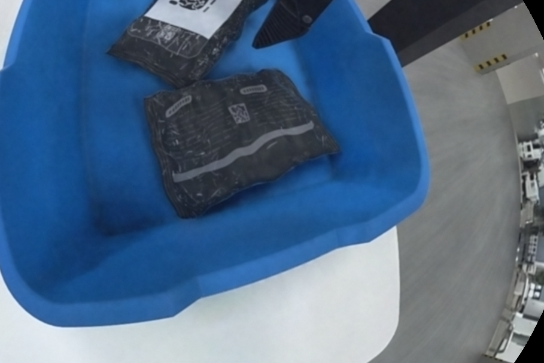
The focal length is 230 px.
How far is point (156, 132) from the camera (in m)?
0.130
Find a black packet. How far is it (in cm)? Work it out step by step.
Position in the image: (227, 139)
Opposite edges: (210, 79), (258, 183)
Apparent size = sqrt((258 - 210)**2 + (183 - 79)**2) = 115 px
Real size ~ 7.3 cm
Distance = focal length * real size / apparent size = 230 * 7.3 / 115 = 14.6 cm
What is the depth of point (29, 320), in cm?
10.5
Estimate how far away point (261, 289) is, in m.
0.159
